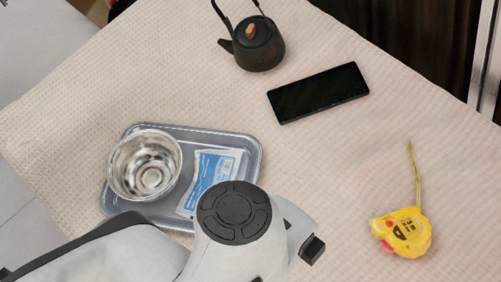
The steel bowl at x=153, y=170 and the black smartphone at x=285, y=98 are 25.8cm apart.
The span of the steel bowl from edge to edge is 13.4cm.
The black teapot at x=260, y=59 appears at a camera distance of 118.3cm.
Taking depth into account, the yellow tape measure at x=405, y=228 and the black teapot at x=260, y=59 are 38.3cm apart.
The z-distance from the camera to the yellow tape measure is 98.1cm.
